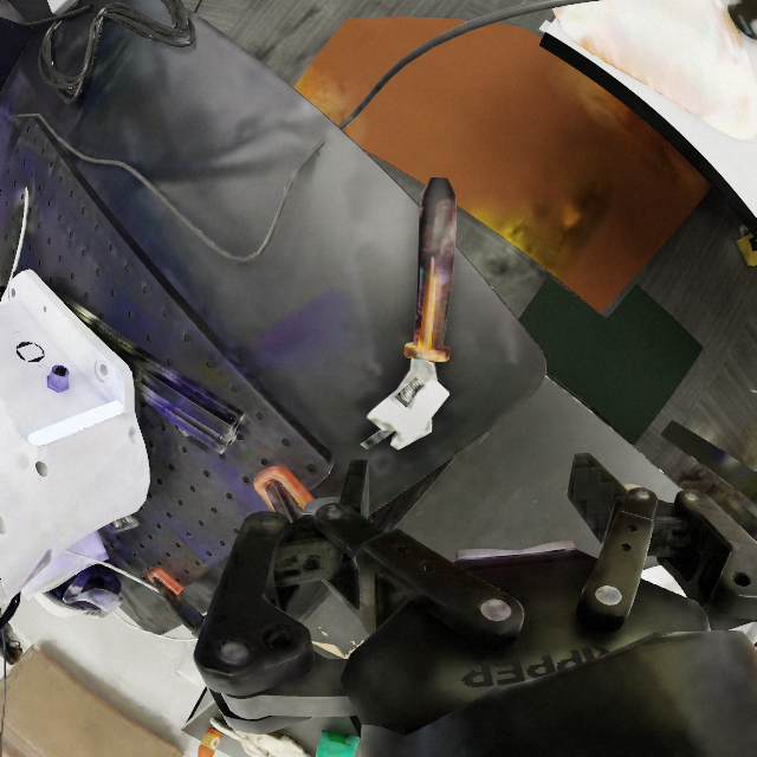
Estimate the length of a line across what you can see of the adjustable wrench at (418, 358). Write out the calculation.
Physical span ≈ 15.4 cm
Opposite edges: (396, 449), (456, 208)
Apparent span = √((456 − 396)² + (449 − 208)²) = 248 px
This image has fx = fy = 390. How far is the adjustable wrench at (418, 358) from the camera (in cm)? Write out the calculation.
Depth = focal length × physical span ÷ apparent span = 390 × 15.4 ÷ 248 = 24.2 cm
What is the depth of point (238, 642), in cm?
6.1
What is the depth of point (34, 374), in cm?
19.1
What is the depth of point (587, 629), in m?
0.061
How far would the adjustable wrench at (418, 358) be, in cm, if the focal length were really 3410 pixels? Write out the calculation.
Depth = focal length × physical span ÷ apparent span = 3410 × 15.4 ÷ 248 = 211.8 cm
